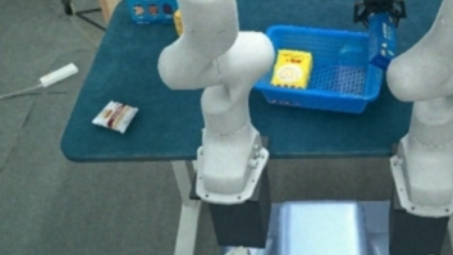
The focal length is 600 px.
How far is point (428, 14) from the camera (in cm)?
197.3
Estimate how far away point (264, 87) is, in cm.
159.2
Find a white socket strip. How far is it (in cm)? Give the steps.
Pixel: (46, 78)
Edge pixels: (42, 83), (75, 66)
Size in the image = √((75 − 42)² + (83 − 66)²) = 37 px
Real size ≈ 16.6 cm
Depth = focal length × real size / size in the image = 600 × 16.6 / 37 = 269.2 cm
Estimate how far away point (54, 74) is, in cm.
282.9
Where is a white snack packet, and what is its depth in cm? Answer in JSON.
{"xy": [122, 119], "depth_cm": 161.9}
